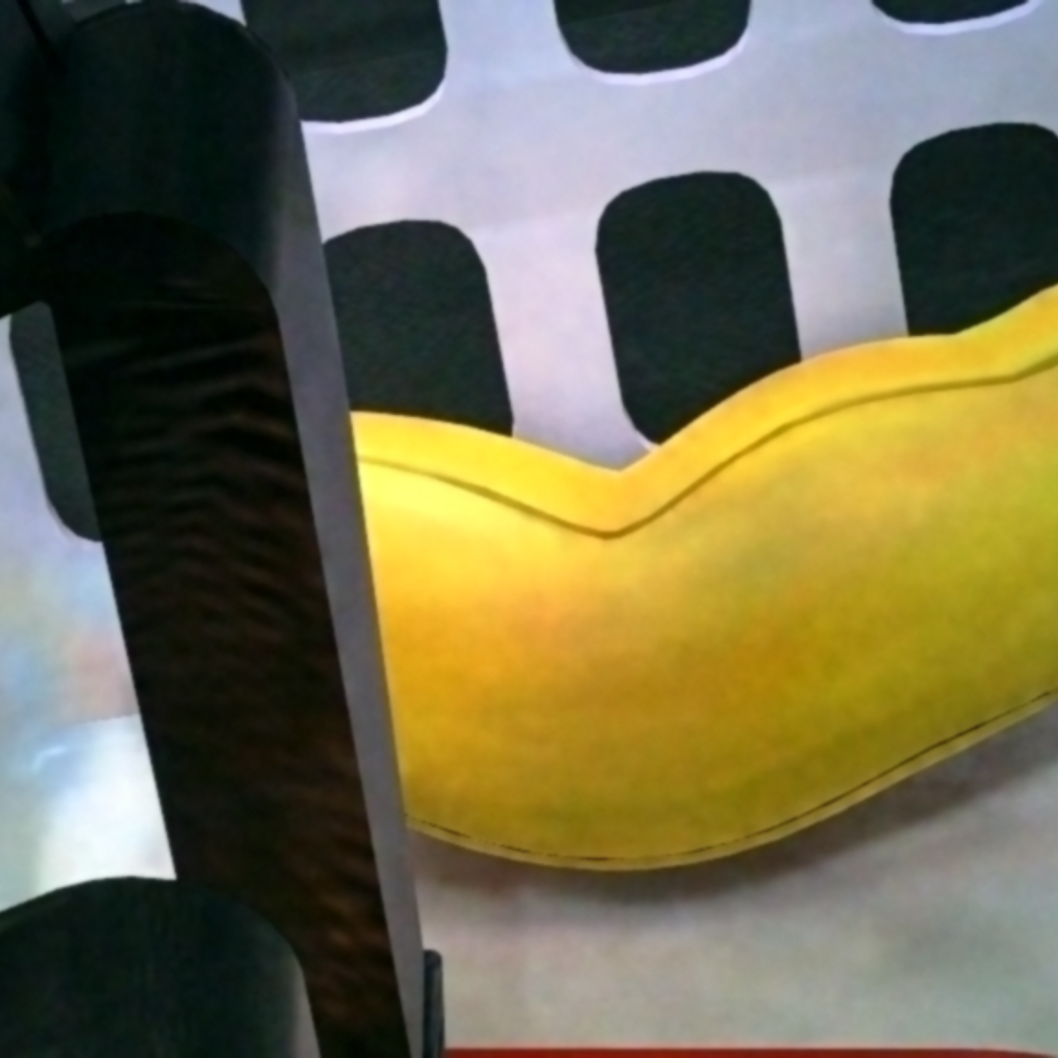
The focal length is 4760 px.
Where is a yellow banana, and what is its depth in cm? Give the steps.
Location: (967, 524)
Opposite edges: (781, 369), (903, 778)
Size in pixels = sqrt((903 - 781)^2 + (778 - 369)^2) = 427 px
Physical size: about 3.4 cm
Distance = focal length * physical size / size in pixels = 4760 * 3.4 / 427 = 37.9 cm
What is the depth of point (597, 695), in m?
0.37
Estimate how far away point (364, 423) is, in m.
0.39
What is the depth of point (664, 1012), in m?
0.38
